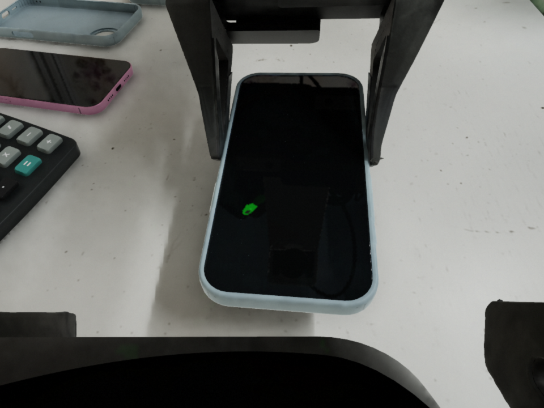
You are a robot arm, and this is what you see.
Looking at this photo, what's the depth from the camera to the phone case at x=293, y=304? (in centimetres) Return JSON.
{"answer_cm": 16.9}
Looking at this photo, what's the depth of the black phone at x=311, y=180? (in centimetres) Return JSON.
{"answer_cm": 20.7}
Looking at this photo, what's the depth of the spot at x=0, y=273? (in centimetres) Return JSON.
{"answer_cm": 22.9}
